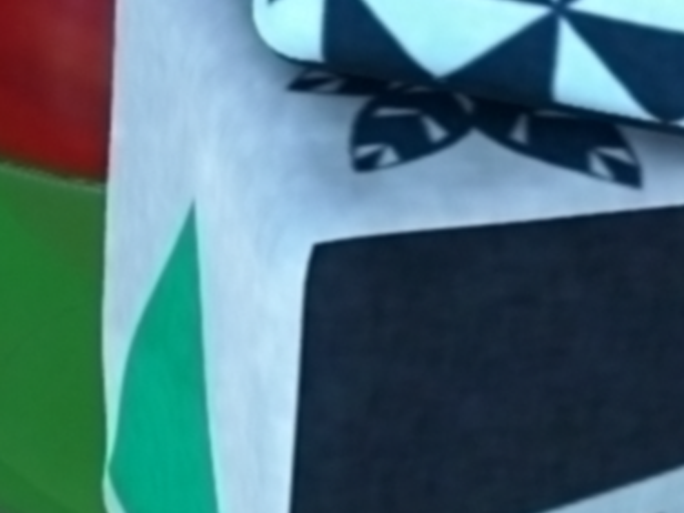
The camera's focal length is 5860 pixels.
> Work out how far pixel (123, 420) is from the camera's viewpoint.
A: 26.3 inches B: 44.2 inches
A
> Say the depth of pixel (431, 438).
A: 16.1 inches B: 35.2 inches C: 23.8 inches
C
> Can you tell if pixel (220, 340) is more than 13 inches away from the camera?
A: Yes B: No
A
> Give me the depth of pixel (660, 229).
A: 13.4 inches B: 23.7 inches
B
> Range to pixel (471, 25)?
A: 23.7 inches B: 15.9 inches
A
